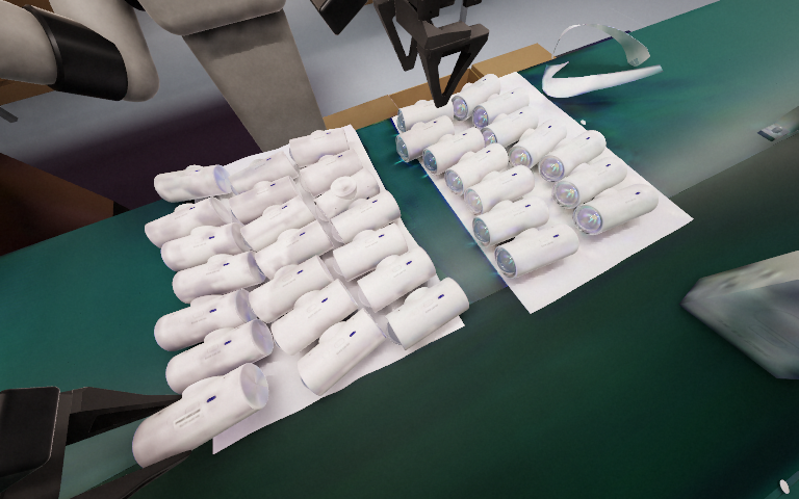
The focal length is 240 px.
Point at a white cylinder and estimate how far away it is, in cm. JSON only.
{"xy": [154, 443], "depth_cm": 21.0}
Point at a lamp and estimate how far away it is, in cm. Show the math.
Position in the image: (632, 197)
Edges: (608, 189), (622, 223)
Apparent size = √((622 - 608)² + (223 - 189)²) = 37 px
True size ≈ 5.4 cm
Distance from the camera = focal length × true size / apparent size = 240 × 5.4 / 37 = 35.0 cm
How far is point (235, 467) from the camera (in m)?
0.268
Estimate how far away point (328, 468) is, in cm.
26.5
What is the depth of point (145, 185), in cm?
143.5
